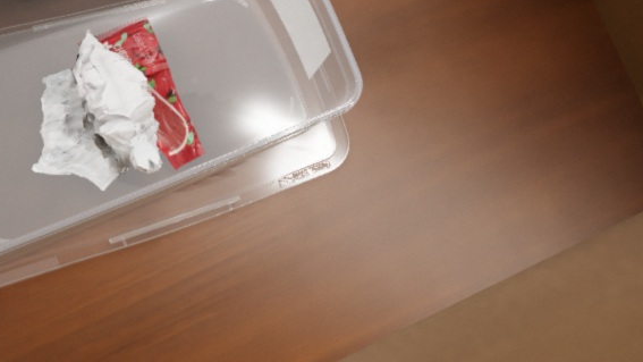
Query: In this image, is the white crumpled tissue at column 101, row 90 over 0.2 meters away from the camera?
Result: Yes.
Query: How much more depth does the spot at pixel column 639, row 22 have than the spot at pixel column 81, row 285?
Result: The spot at pixel column 639, row 22 sits 0.12 meters further back.
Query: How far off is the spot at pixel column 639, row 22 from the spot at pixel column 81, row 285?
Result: roughly 0.57 meters
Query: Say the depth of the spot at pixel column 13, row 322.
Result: About 0.43 meters.
